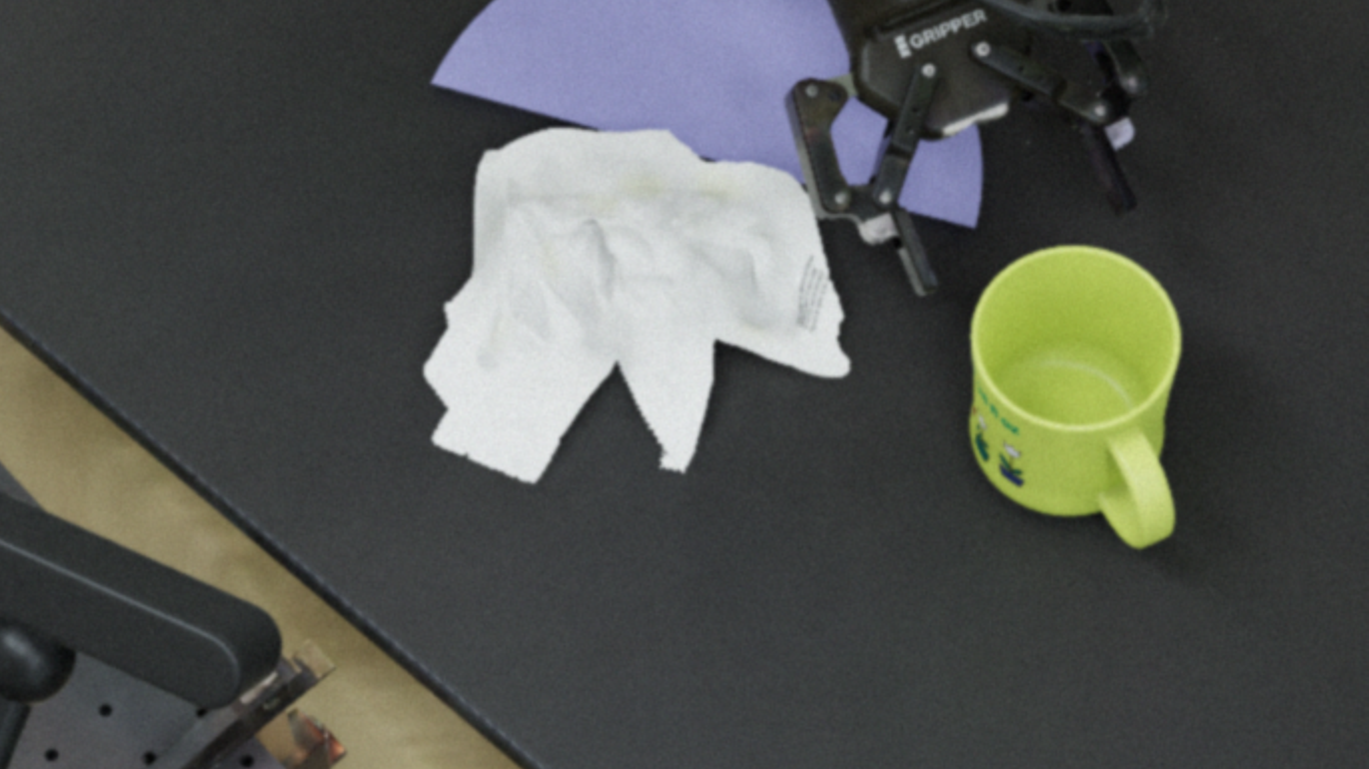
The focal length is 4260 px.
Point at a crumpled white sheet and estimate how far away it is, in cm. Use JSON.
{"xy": [590, 244], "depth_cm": 189.2}
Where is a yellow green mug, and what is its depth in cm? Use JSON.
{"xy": [1048, 382], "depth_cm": 187.1}
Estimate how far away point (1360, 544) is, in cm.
182.9
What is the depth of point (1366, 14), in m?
1.95
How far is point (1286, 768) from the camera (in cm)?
178.8
